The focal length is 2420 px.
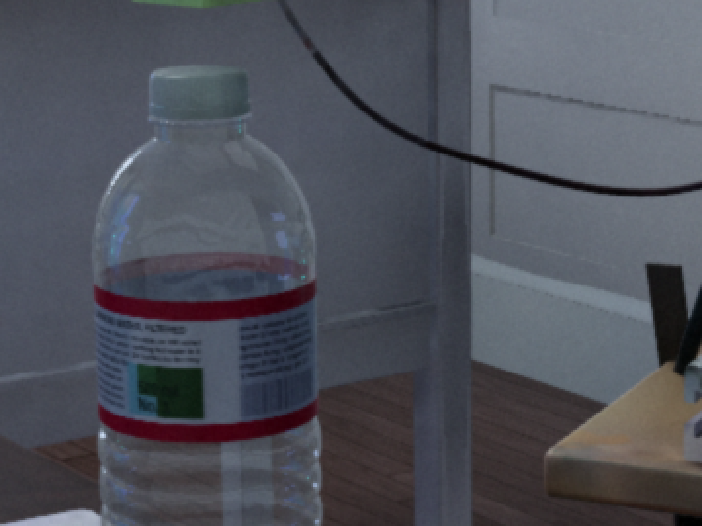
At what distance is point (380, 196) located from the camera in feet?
8.000

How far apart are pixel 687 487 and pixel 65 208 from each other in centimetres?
137.8

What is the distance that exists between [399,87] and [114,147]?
33.3cm

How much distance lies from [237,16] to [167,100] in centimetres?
165.0

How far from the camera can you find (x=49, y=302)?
2.233 meters

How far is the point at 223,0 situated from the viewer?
656 millimetres

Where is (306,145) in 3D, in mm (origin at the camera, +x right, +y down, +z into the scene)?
(-44, -115, 2374)

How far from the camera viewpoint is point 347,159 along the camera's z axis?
2.406 metres

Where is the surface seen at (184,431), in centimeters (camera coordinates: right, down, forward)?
(-4.6, 4.6, 66.4)

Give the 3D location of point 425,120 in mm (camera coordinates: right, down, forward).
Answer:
(75, -145, 2456)

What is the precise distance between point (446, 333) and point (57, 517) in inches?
63.34

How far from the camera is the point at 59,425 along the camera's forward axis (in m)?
2.262

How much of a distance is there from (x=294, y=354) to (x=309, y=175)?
5.625 ft

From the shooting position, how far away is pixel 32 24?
2.174 meters

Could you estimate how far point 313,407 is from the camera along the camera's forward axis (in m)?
0.686

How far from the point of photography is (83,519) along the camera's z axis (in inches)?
35.57

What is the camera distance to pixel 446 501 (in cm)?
254.0

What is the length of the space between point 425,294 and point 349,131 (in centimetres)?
20.2
